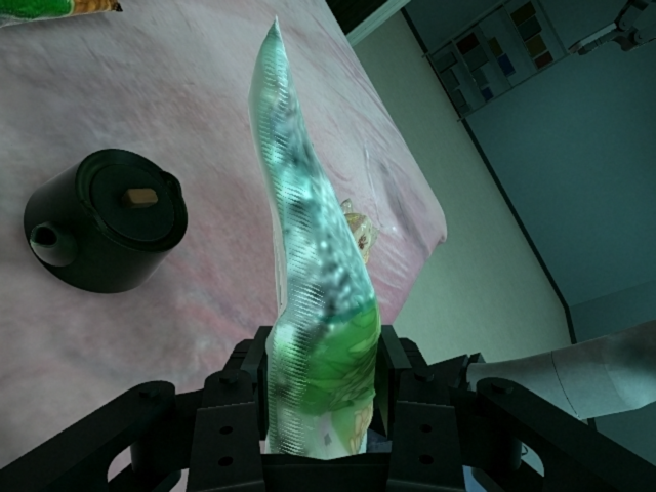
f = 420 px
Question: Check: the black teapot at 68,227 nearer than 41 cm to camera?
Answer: yes

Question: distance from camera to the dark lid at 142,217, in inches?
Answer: 11.5 in

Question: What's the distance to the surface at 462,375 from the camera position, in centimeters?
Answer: 76.7 cm

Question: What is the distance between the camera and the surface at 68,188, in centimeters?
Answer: 26.2 cm

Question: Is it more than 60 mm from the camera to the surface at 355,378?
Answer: yes

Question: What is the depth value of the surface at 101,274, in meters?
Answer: 0.282 m

